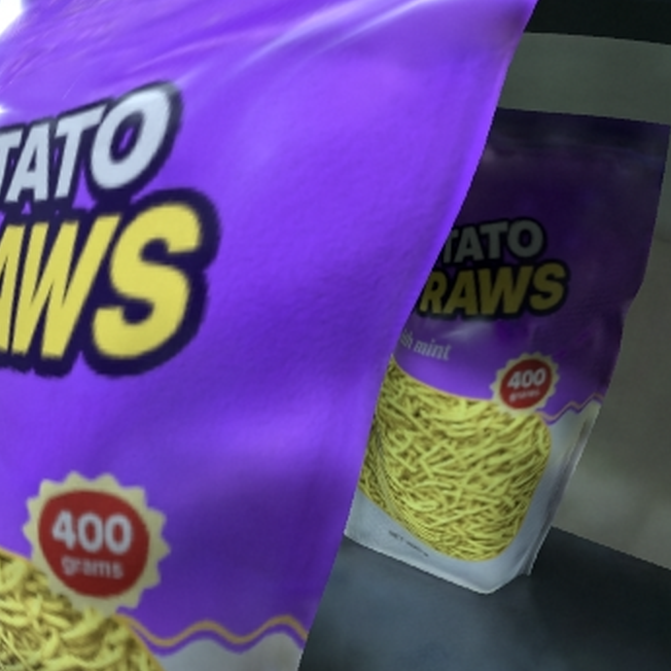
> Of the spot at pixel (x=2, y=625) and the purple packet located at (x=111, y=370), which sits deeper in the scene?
The spot at pixel (x=2, y=625)
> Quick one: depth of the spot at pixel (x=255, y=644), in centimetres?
11.2 centimetres
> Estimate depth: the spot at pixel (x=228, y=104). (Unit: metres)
0.088 metres
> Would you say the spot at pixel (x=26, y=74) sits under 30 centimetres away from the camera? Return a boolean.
True
